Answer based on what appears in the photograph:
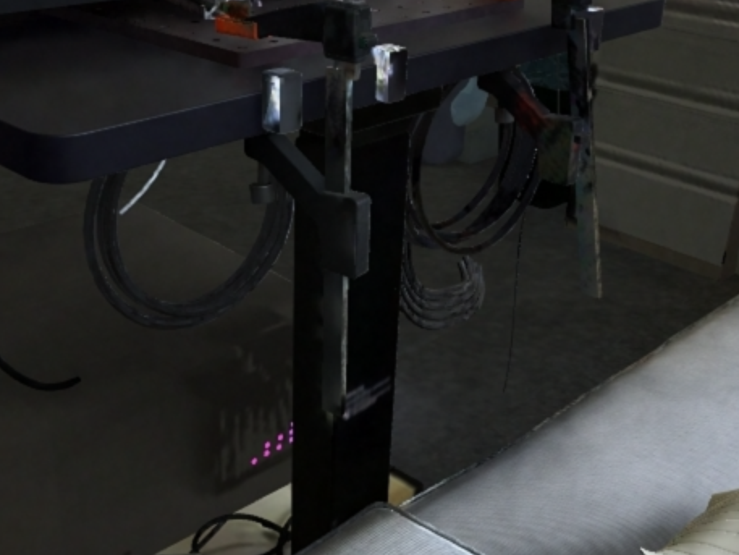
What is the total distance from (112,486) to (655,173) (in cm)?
150.3

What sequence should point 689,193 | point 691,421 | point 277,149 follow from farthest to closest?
1. point 689,193
2. point 691,421
3. point 277,149

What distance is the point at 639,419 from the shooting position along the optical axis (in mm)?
850

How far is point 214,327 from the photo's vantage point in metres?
1.13

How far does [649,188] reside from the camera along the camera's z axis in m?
2.18

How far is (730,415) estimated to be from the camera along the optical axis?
2.820 feet

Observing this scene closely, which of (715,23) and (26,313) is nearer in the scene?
(26,313)

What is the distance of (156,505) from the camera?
107.5 centimetres

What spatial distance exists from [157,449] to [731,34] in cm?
145.3

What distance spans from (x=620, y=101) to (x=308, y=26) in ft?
5.73

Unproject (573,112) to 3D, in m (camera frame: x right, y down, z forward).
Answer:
(0.153, -0.124, 0.754)

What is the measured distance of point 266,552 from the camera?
1.10 m

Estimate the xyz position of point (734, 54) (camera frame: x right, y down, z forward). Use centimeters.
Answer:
(71.2, -43.5, 197.1)

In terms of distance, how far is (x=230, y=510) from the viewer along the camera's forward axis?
116.5 cm

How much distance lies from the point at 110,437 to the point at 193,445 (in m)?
0.11

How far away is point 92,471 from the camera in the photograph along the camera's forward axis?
996 mm

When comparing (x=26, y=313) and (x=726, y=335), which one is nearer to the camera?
(x=726, y=335)
